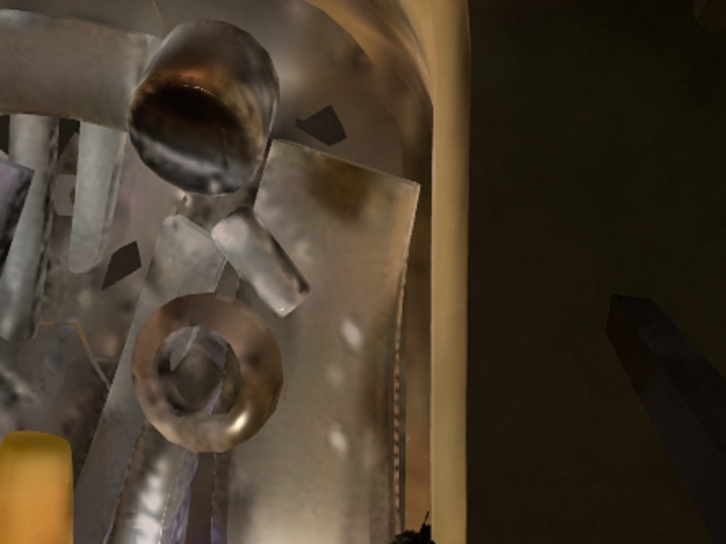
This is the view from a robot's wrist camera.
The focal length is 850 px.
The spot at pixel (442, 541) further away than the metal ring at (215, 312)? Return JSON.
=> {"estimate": false}
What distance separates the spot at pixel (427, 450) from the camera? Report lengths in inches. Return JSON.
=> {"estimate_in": 5.8}
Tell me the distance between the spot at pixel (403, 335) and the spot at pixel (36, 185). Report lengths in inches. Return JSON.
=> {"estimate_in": 2.3}
